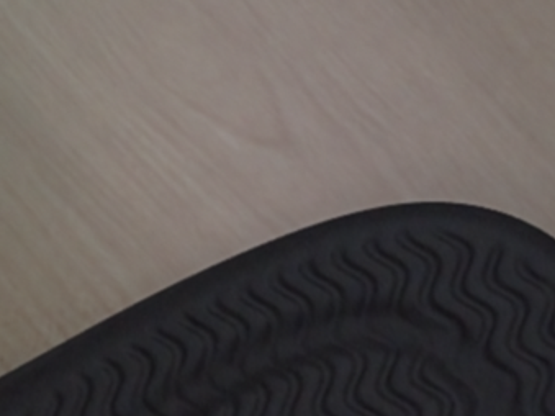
Between the surface at column 320, row 370 and the surface at column 545, row 375, the distance is 1.7 inches.
The image puts the surface at column 159, row 354 at a depth of 23.3 inches.
Between the surface at column 529, row 256 and the surface at column 500, row 161, the distance is 4.0 inches.
